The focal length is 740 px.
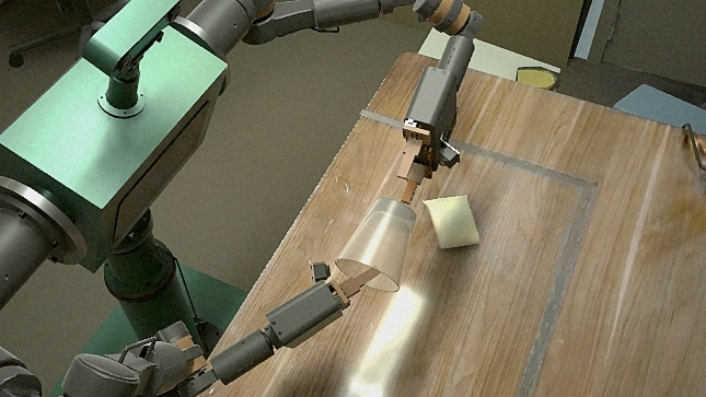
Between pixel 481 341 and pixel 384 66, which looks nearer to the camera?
pixel 481 341

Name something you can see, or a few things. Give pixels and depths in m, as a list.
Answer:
- translucent cup (386,215): 0.982 m
- yellow sponge (459,226): 1.289 m

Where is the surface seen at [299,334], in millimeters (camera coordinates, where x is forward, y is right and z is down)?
(946, -69, 173)

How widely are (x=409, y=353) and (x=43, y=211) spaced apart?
581mm

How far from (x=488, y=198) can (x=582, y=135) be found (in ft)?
0.833

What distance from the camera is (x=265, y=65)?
2.903 m

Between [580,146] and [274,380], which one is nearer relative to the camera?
[274,380]

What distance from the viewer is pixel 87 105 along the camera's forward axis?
3.406 feet

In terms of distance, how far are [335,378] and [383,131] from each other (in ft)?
1.740

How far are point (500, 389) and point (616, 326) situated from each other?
224 millimetres

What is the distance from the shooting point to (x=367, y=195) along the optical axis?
1365 mm

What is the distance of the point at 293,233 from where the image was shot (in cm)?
131.4

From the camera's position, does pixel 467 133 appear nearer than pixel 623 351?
No

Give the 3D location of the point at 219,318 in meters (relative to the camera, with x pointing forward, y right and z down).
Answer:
(1.925, -0.348, 0.314)

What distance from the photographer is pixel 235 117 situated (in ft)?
8.938

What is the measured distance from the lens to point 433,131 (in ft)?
3.270

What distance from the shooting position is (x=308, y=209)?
4.418ft

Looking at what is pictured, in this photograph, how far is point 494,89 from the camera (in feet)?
5.035
